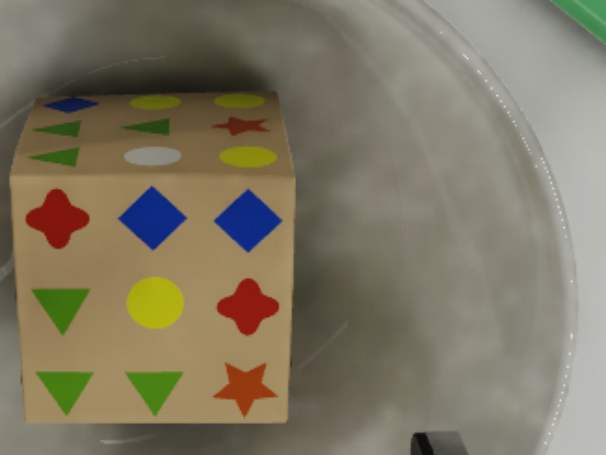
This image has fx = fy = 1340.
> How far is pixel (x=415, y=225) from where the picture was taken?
29.8 centimeters
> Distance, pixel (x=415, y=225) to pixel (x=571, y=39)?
5.7 centimeters
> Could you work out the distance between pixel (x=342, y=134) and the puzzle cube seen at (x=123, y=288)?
7.0 centimeters
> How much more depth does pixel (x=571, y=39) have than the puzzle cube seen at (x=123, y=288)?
5.9 centimeters
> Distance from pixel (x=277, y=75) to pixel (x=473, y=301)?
6.5 centimeters
